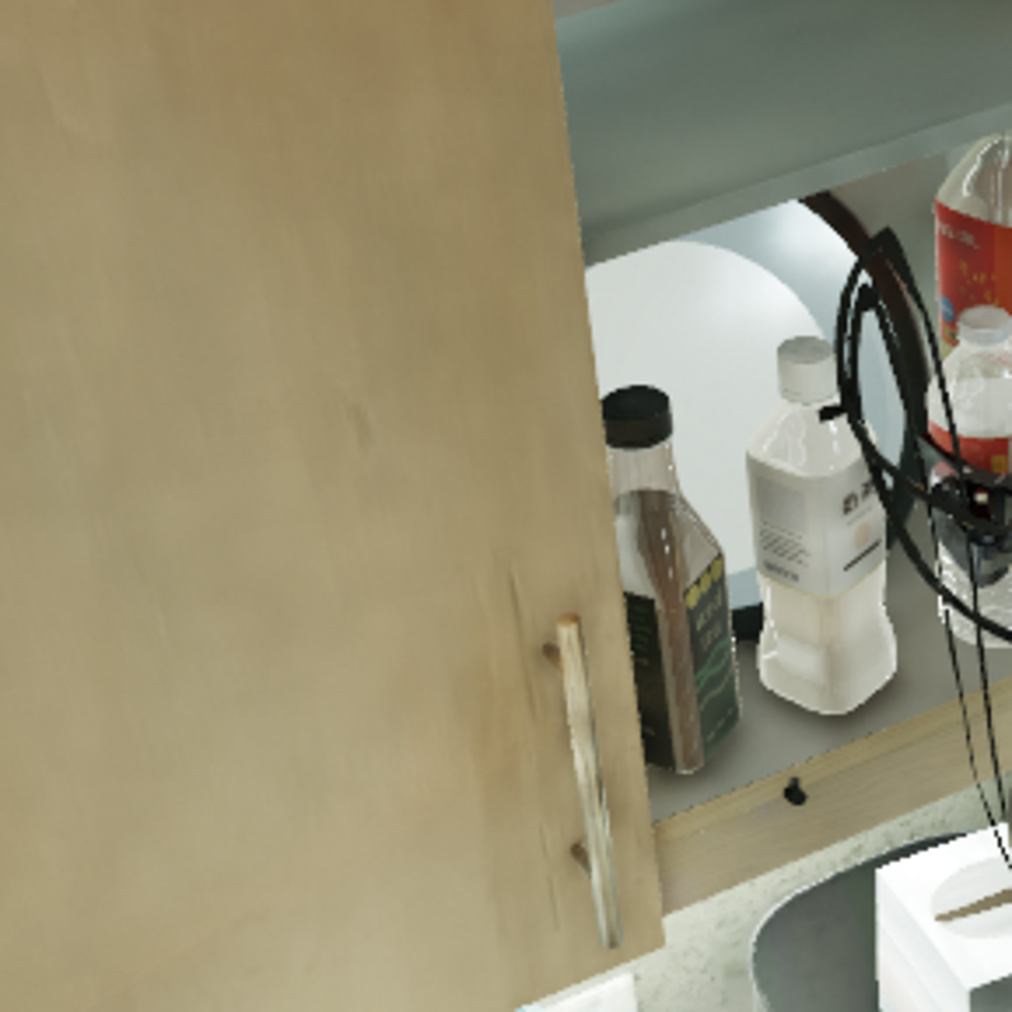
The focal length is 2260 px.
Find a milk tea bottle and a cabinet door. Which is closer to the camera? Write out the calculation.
Milk tea bottle: pixel (842, 660), depth ~ 124.1 cm
Cabinet door: pixel (127, 435), depth ~ 96.6 cm
Compare the depths: 96.6 < 124.1
Closer: cabinet door
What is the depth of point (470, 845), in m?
1.129
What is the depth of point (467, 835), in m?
1.125
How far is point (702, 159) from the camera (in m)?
1.116
